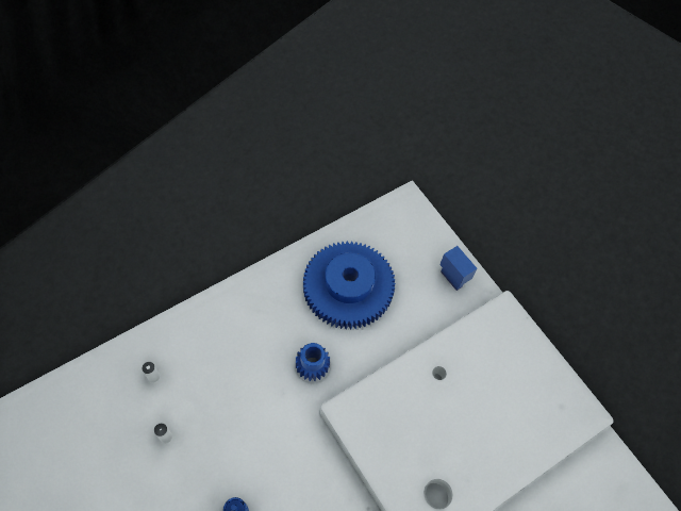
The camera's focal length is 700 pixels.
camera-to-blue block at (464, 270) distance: 0.46 m
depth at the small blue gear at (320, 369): 0.44 m
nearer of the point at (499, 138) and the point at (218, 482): the point at (218, 482)
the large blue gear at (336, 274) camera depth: 0.46 m
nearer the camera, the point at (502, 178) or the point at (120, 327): the point at (120, 327)
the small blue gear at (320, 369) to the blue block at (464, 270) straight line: 0.11 m
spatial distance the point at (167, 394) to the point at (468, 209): 0.25 m
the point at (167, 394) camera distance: 0.44 m
